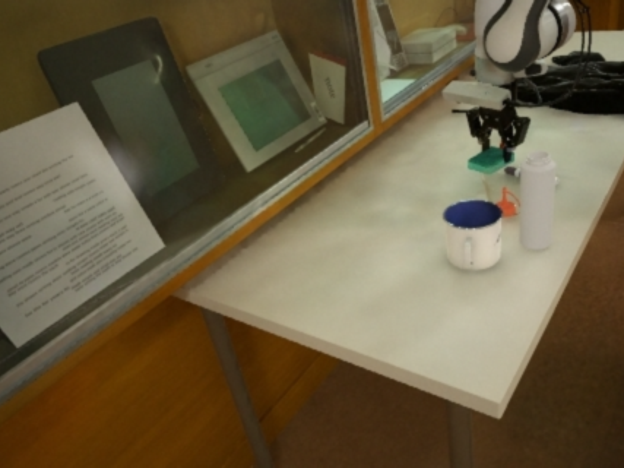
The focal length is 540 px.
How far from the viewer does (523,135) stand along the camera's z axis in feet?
3.521

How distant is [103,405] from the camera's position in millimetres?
1099

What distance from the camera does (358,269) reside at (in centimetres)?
96.3

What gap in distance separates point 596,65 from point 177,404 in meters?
1.468

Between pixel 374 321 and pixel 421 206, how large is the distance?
36.2 cm

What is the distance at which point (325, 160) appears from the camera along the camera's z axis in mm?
1145

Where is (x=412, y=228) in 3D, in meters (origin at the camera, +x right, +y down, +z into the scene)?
(0.198, -0.010, 1.048)

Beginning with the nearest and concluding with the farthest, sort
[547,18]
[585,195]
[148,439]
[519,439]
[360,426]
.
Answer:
[547,18]
[585,195]
[148,439]
[519,439]
[360,426]

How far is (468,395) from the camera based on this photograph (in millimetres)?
689

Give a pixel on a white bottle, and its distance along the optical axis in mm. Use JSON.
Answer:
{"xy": [532, 236], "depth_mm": 902}

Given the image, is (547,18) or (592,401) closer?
(547,18)

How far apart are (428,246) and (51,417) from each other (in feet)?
2.523

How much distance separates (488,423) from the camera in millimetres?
1473

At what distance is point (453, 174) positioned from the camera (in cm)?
121.4

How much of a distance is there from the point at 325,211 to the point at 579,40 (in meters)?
1.399

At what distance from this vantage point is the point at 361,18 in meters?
1.156

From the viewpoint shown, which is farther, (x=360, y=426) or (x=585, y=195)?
(x=360, y=426)

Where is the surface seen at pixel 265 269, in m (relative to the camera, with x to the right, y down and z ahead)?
(-0.088, 0.068, 1.019)
